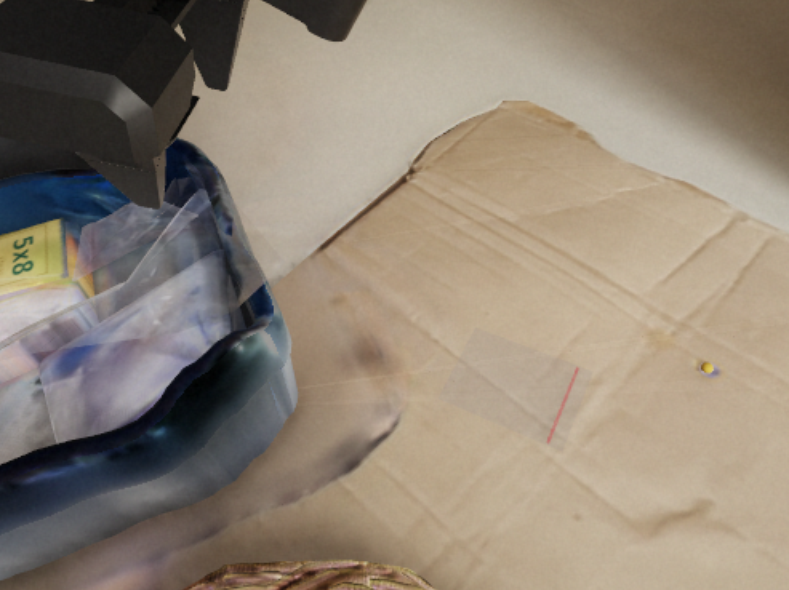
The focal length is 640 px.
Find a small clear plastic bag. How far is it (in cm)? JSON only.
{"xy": [485, 382], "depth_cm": 38.7}
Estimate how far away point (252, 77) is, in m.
0.637
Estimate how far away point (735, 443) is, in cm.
35.3
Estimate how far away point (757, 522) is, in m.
0.326
